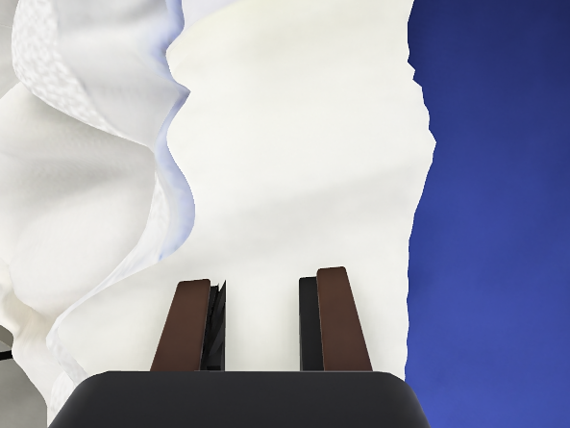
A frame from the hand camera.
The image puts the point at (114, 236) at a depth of 13.0 centimeters.
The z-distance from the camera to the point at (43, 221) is 13.8 centimeters.
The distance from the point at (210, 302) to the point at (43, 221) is 6.3 centimeters.
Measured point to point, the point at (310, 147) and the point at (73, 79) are 4.0 centimeters apart.
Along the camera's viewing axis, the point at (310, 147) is 9.3 centimeters out.
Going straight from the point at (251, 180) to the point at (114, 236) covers 5.2 centimeters.
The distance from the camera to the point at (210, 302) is 9.4 centimeters.
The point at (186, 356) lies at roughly 8.4 centimeters from the camera.
